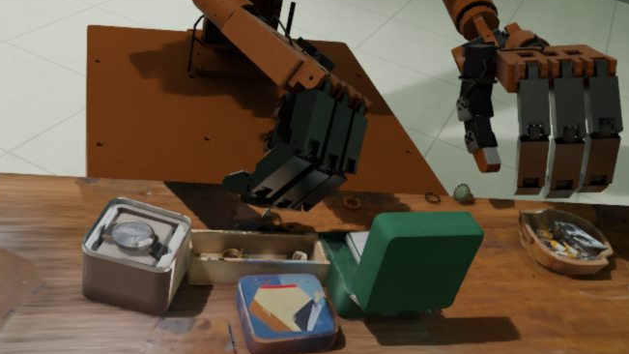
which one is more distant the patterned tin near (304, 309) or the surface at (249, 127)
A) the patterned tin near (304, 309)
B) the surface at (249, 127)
B) the surface at (249, 127)
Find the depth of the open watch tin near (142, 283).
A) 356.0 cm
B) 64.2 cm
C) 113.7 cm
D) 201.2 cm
B) 64.2 cm
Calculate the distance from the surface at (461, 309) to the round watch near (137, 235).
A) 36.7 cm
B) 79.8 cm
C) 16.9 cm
A) 36.7 cm
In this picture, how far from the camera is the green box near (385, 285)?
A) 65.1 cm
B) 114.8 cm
A) 65.1 cm
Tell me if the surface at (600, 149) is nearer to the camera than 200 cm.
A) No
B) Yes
B) Yes
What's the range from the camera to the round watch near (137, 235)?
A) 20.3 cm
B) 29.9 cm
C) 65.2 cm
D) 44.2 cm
C) 65.2 cm
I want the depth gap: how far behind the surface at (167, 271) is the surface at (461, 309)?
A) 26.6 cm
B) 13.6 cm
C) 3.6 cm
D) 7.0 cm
B) 13.6 cm
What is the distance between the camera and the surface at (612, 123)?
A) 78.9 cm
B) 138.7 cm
A) 78.9 cm
